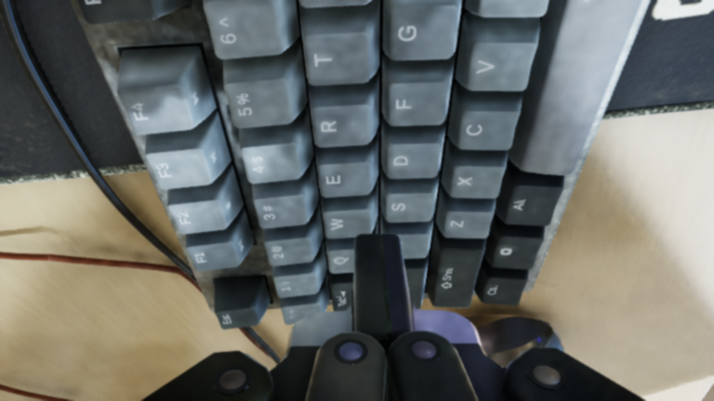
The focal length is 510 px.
Q: What depth would a depth sensor at the camera report for the spot at pixel [44, 243]? I need it in cm. Just the number.
A: 22.2
Q: gap between jaw tips and the black keyboard cable at [45, 96]? I need it in cm. Just the number.
A: 11.3
Q: In 3D, how far are the fingertips from the red mouse cable at [25, 257]? I need it in cm. Just the number.
A: 16.4
Q: For the fingertips to meet the spot at pixel [239, 163], what sideways, vertical and forward/back shift is required? I need it in cm. Just the number. Positive means right and up and forward.
A: (-3.9, +1.6, +2.9)
Q: Tell me the sideways distance I'd have to cover to line up with the spot at pixel [44, 243]. I need it in cm. Just the number. Positive means right.
A: -14.2
Q: Gripper-to-spot at pixel [85, 27] alignment offset, please. I need it in cm. Just the number. Count right and up as positive.
A: (-6.7, +5.7)
Q: How far back from the lens is the spot at pixel [85, 27]? I need it in cm. Just the number.
A: 11.5
